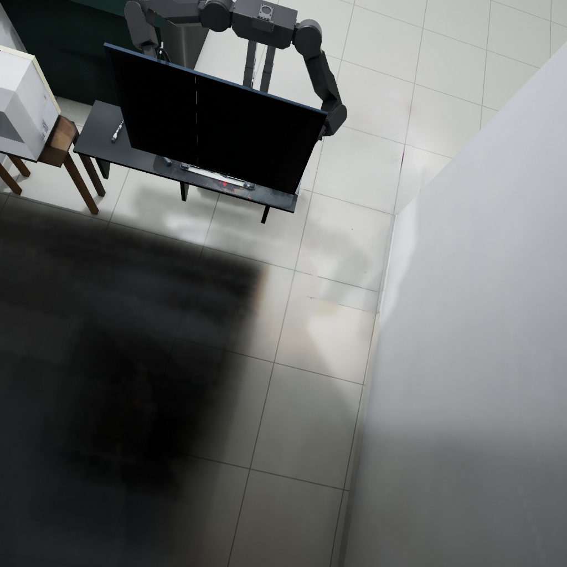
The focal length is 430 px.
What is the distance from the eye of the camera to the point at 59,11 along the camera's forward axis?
7.304ft

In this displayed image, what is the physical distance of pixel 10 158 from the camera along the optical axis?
99.87 inches

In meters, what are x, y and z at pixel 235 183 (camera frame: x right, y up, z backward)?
(-0.241, 0.500, -2.128)

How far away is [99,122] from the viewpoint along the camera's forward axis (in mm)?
2105

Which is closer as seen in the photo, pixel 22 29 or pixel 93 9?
pixel 93 9

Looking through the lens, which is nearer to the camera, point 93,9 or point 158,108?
point 158,108

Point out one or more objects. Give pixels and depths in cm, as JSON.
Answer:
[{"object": "wooden stool", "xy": [63, 139], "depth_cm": 206.8}]

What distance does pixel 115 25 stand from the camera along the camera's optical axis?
2.24 m

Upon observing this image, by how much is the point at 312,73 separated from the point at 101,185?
1.52 meters

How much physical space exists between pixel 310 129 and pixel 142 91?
24.64 inches

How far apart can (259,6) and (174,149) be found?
0.69 meters

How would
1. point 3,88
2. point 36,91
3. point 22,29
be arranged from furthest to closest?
1. point 22,29
2. point 36,91
3. point 3,88

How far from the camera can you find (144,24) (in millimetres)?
1839

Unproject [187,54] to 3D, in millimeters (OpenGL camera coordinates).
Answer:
(-648, 1553, -2900)

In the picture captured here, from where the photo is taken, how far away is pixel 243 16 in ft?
5.84

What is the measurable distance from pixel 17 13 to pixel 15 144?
3.129 ft

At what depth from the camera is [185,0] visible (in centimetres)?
181.8

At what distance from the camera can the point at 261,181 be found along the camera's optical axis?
194.6 centimetres
